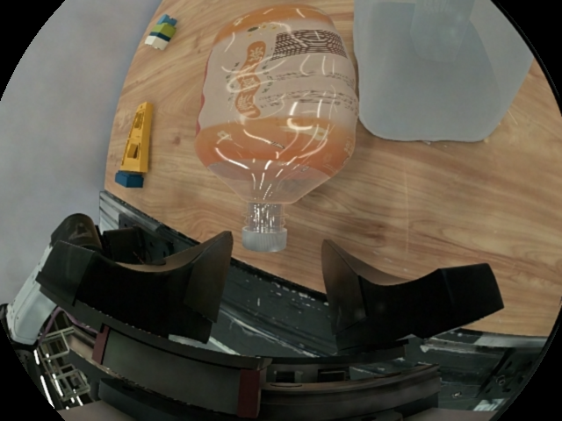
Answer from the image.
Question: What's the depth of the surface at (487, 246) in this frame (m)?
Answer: Around 0.102 metres.

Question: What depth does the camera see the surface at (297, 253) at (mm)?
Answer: Around 175 millimetres.

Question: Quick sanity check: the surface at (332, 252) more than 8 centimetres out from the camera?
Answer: Yes.

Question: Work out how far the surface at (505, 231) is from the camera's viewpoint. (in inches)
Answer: Around 3.7 inches.

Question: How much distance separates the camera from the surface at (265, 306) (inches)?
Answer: Around 7.5 inches.

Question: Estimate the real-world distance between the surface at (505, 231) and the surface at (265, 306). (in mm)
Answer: Around 229 millimetres.

